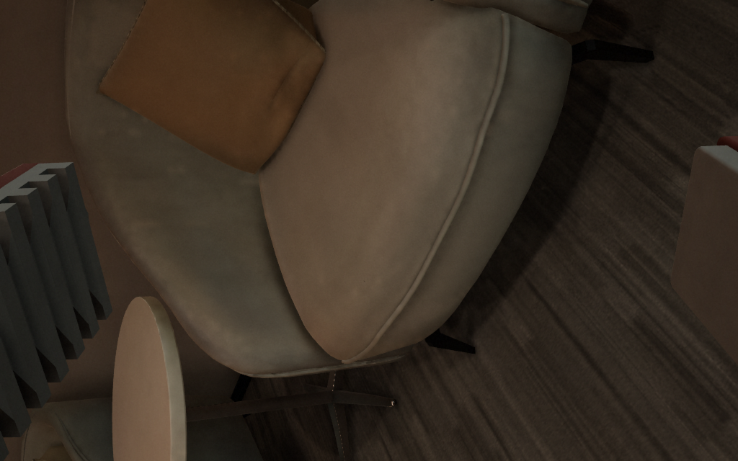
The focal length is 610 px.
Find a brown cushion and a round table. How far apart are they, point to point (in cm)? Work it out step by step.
Brown cushion: pixel (169, 64), depth ≈ 112.9 cm
Round table: pixel (138, 412), depth ≈ 142.5 cm
Difference in the image plane ≈ 75.1 cm
Depth difference = 142.5 - 112.9 = 29.6 cm
Distance = sqrt(difference in the image plane^2 + depth difference^2) = sqrt(75.1^2 + 29.6^2) = 80.7 cm
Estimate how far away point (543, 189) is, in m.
1.201
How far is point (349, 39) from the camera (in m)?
0.989
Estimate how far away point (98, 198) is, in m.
1.304
